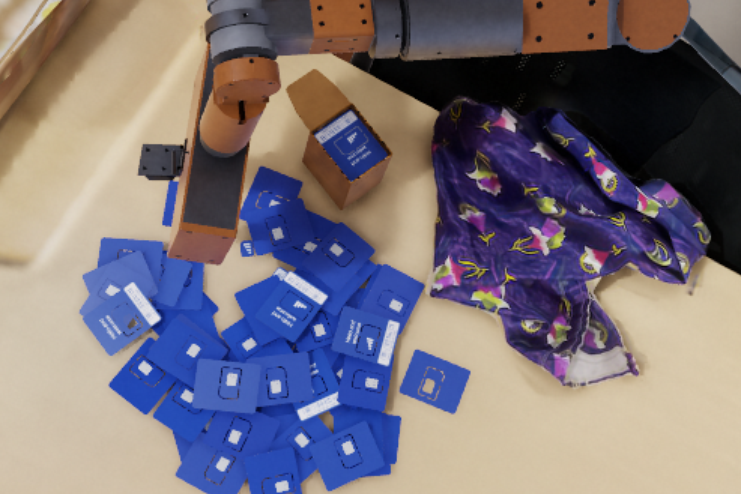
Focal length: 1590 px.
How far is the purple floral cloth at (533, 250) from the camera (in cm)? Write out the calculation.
Actual size ≈ 18.8 cm
Endpoints: (491, 315), (602, 148)
Size in pixels = √((602 − 491)² + (315 − 148)²) = 201 px
Depth = focal length × actual size / size in pixels = 1590 × 18.8 / 201 = 148.7 cm
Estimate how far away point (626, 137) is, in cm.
157.0
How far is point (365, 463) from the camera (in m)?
1.412
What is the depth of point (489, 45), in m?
1.167
